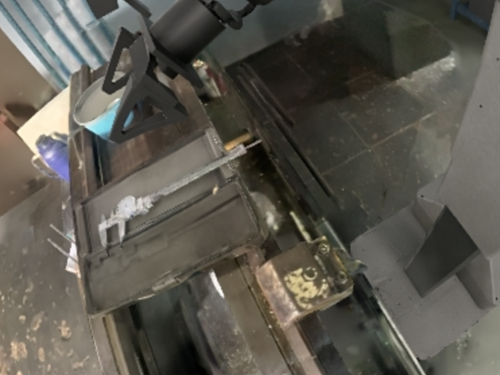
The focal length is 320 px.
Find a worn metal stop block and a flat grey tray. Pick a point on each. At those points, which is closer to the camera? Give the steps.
Worn metal stop block: at (290, 282), depth ≈ 36.9 cm
Flat grey tray: at (175, 248), depth ≈ 45.1 cm
Comparison: 36.9 < 45.1
Closer to the camera: worn metal stop block
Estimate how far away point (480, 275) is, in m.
0.789
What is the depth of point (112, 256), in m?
0.473
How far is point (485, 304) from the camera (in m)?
0.790
